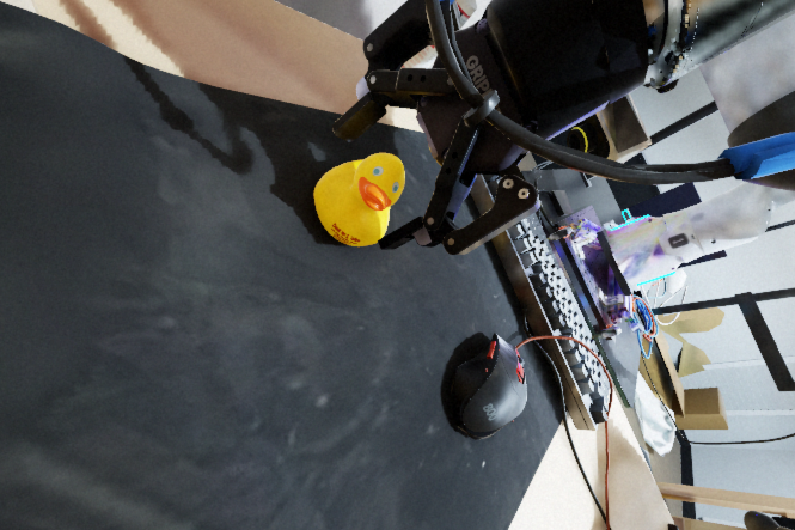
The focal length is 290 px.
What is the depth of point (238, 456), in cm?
13.3
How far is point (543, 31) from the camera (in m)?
0.125
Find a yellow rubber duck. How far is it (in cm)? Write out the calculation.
Pixel: (349, 218)
Edges: (318, 216), (402, 190)
Size in pixels = sqrt((402 - 318)^2 + (216 - 190)^2) = 88 px
Real size: about 6.3 cm
Depth = focal length * real size / size in pixels = 290 * 6.3 / 88 = 20.8 cm
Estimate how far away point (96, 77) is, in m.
0.144
